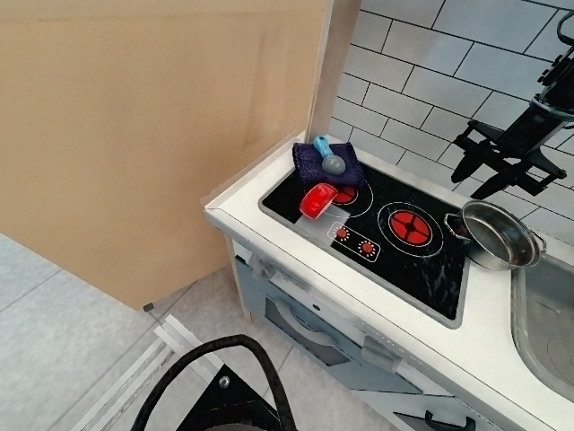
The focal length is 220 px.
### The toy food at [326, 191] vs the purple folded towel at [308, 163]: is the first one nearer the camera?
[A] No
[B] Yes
B

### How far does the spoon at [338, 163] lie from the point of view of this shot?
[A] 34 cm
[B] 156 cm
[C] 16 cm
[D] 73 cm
A

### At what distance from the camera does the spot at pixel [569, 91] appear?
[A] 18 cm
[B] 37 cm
A

